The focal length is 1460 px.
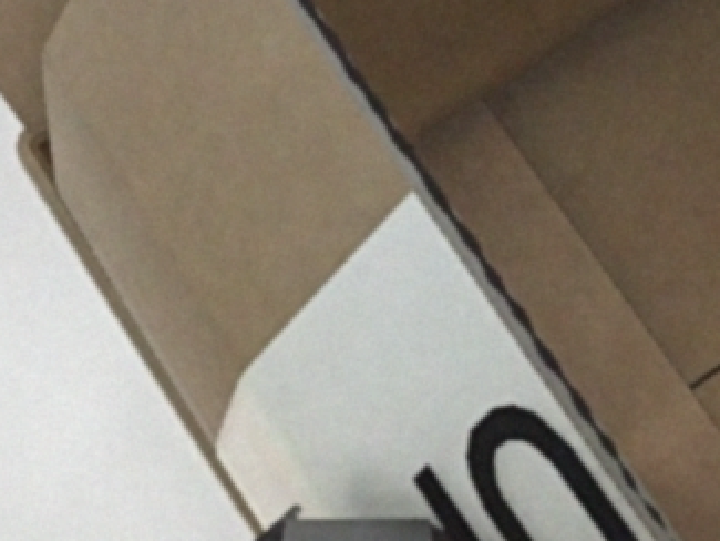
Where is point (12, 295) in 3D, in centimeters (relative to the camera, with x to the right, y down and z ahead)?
(-6.5, 0.5, 27.7)

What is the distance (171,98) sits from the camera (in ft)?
0.422

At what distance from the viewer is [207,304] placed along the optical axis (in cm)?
13.4

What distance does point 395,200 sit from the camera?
11.3 centimetres

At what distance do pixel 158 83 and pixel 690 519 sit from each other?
0.160 metres

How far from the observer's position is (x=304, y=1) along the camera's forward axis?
0.115 m

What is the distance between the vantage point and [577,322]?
26.4cm

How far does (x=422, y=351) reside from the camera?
0.115 meters

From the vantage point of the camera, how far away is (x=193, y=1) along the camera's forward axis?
0.123 m

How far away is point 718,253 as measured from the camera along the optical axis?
0.268m

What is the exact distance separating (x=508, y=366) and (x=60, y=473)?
17.7cm

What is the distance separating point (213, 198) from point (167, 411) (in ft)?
0.485

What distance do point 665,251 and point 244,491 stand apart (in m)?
0.133

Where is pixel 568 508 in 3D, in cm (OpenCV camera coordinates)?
(1.6, 1.8, 10.9)

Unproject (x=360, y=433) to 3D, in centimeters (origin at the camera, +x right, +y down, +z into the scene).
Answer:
(0.0, 1.4, 12.4)

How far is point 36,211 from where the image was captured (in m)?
0.280
